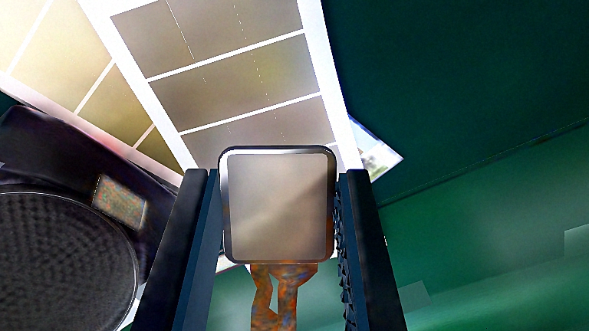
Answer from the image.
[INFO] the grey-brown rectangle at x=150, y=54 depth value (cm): 20.9
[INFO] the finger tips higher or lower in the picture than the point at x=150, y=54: lower
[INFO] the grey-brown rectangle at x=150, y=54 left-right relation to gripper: left
